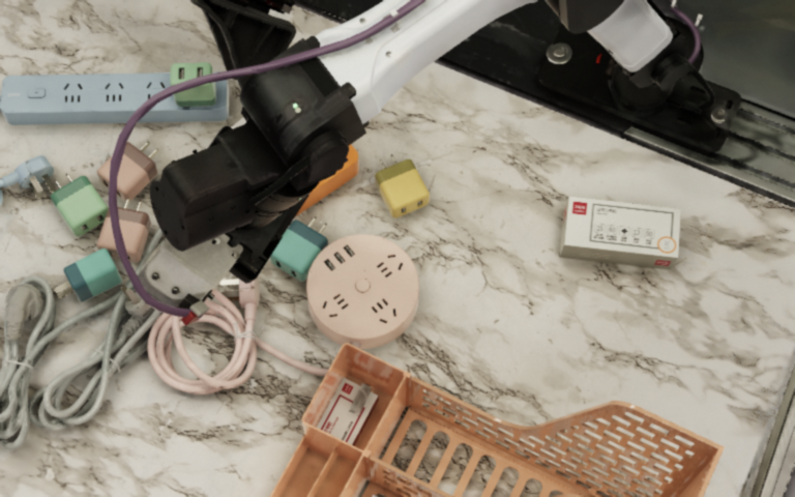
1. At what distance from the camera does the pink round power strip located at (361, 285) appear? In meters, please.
approx. 1.34 m
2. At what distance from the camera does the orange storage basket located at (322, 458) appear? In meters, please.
approx. 1.31 m
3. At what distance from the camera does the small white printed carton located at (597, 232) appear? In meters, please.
approx. 1.37 m
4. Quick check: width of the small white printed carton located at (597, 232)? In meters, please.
approx. 0.06 m
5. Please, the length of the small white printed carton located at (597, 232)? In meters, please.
approx. 0.11 m
